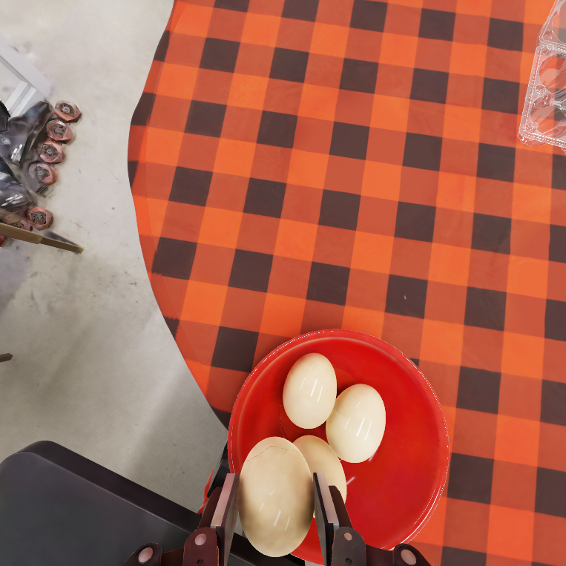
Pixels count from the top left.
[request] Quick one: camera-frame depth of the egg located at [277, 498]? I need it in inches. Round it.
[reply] Around 5 inches.
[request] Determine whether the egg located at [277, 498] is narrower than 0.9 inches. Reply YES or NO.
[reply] NO.
